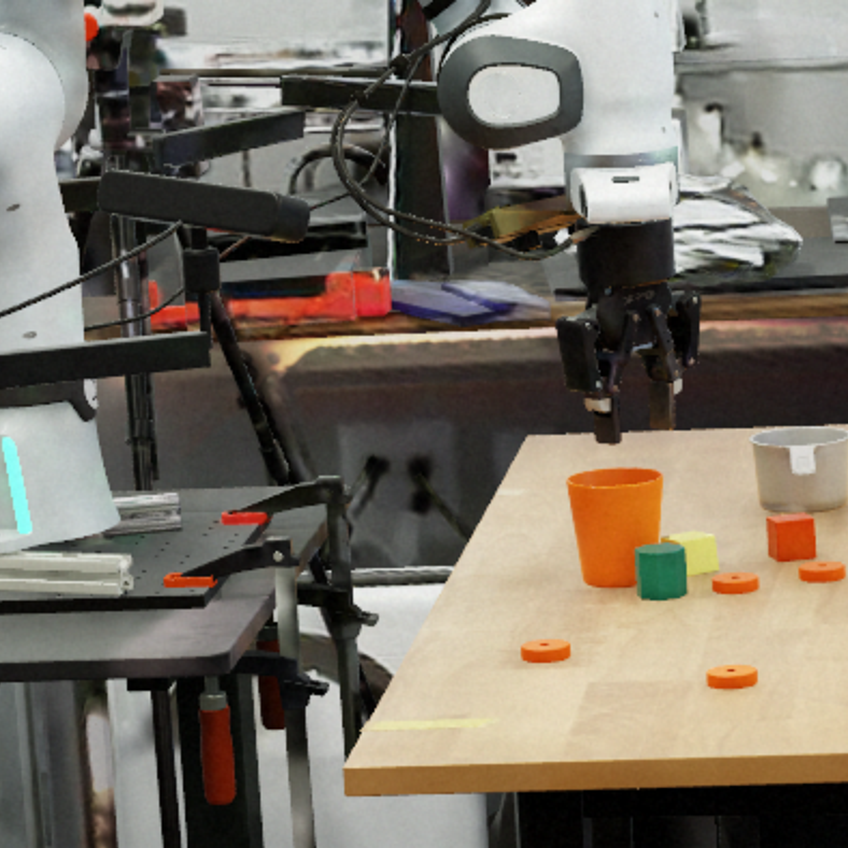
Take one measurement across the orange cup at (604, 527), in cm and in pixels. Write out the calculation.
Real size ≈ 6.7 cm
Endpoints: (574, 527), (660, 527)
Apparent size = 660 − 574 = 86 px
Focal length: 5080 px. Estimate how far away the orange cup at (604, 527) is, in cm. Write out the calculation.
Distance from the camera = focal length × real size / apparent size = 5080 × 6.7 / 86 = 395.8 cm
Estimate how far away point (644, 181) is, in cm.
383.5
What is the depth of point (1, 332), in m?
3.896
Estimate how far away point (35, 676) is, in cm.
371.3
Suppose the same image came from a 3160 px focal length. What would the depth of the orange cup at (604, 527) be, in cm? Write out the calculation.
Distance from the camera = focal length × real size / apparent size = 3160 × 6.7 / 86 = 246.2 cm
